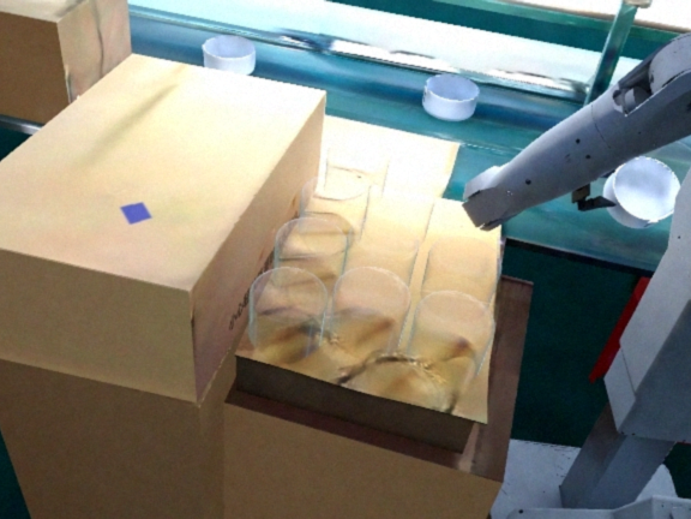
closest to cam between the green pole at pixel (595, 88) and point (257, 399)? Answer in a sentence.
It's point (257, 399).
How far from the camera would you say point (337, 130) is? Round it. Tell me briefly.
2.2 metres from the camera.
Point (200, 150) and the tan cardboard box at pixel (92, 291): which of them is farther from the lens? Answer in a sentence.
That's point (200, 150).
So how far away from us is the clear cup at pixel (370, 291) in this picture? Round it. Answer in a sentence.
I'd estimate 1.5 metres.
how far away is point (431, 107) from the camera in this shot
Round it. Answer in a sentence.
I'd say 2.3 metres.
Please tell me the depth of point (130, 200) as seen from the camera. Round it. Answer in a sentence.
The depth is 1.4 metres.
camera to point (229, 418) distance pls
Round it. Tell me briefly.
About 1.6 metres.
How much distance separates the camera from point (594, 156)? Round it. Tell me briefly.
Close to 1.2 metres.
